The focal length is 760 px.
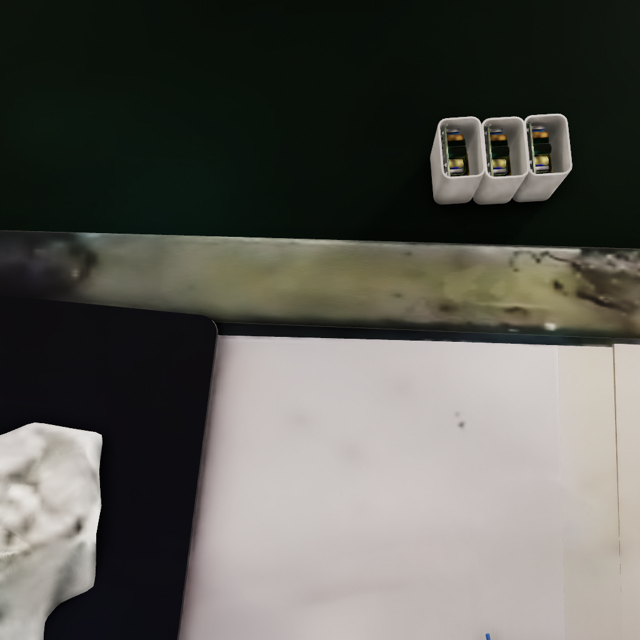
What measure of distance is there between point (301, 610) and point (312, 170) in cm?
26.4

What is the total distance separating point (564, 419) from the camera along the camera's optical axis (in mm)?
432

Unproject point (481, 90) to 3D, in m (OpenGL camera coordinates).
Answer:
(0.104, 0.147, -0.487)

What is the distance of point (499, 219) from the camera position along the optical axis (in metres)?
0.473

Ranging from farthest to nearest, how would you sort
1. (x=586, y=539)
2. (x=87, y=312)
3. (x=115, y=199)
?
(x=115, y=199) → (x=87, y=312) → (x=586, y=539)

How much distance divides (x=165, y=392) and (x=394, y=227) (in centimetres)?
17.2

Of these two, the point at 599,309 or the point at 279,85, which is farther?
the point at 279,85

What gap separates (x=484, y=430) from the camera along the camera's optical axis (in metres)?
0.433

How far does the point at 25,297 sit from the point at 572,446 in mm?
330

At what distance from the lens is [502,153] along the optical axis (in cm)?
43.7

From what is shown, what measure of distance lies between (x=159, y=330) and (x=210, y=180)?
0.106 meters

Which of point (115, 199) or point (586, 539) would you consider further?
point (115, 199)

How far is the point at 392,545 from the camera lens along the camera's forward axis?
42.5 centimetres

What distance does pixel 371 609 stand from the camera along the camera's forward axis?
0.420 meters

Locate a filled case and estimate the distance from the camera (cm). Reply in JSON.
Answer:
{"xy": [499, 172], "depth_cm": 43.3}

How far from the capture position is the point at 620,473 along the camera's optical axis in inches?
16.77

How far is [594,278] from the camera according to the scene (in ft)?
1.458

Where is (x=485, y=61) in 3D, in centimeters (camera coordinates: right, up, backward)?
(10.7, 16.7, -49.1)
